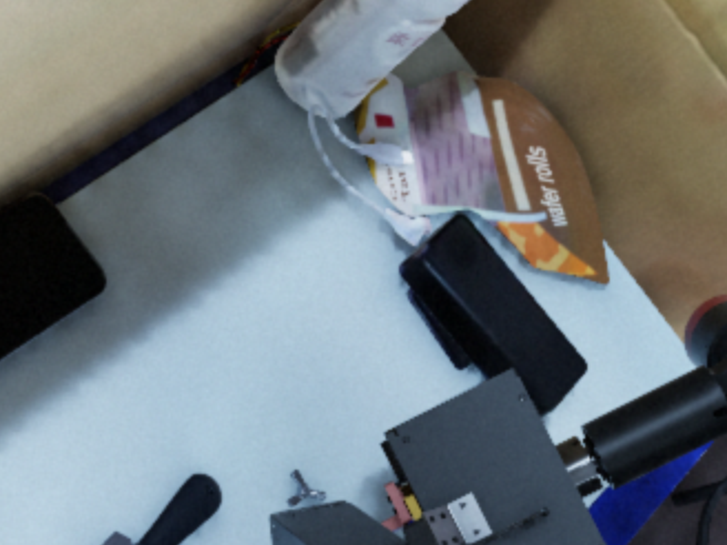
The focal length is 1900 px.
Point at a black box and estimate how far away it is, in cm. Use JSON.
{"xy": [517, 337], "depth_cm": 131.4}
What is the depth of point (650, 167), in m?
1.41
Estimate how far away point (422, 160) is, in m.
1.36
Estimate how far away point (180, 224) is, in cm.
122.8
